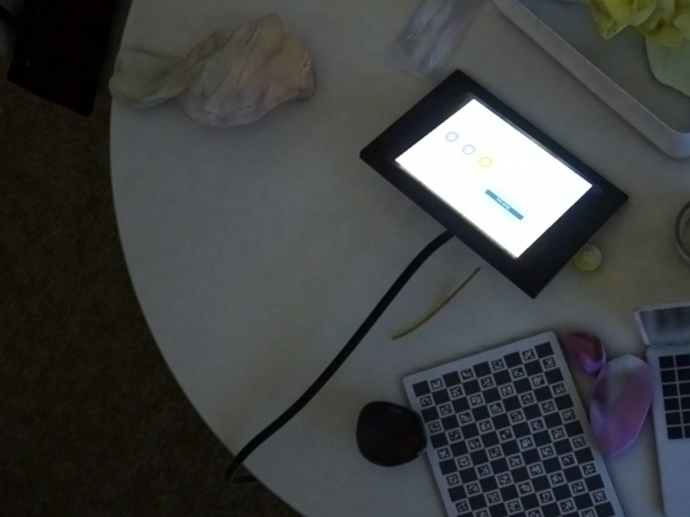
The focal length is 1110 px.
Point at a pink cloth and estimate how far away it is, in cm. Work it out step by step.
Pixel: (227, 93)
Opposite edges: (181, 91), (308, 54)
Size in the image = sqrt((308 - 181)**2 + (91 - 54)**2) = 132 px
Physical size ~ 18.5 cm
Depth = focal length * physical size / size in the image = 1110 * 18.5 / 132 = 155.6 cm
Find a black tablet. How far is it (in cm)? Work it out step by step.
Pixel: (490, 167)
Opposite edges: (410, 108), (581, 248)
Size in the image = sqrt((581 - 410)**2 + (248 - 108)**2) = 221 px
Physical size ~ 30.3 cm
Depth = focal length * physical size / size in the image = 1110 * 30.3 / 221 = 152.2 cm
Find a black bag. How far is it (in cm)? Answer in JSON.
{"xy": [60, 69], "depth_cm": 187.1}
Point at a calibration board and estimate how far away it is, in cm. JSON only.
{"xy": [514, 514], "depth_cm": 140.8}
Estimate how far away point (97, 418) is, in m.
2.352
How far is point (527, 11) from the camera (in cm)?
137.6
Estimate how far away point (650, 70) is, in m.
1.495
